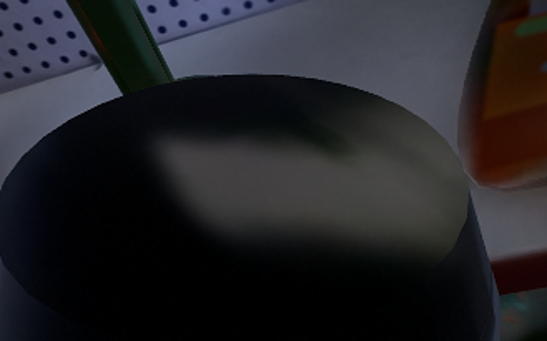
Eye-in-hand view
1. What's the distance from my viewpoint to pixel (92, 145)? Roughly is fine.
6 cm
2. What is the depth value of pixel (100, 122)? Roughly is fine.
7 cm
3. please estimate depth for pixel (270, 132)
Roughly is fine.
7 cm
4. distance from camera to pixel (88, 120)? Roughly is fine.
7 cm
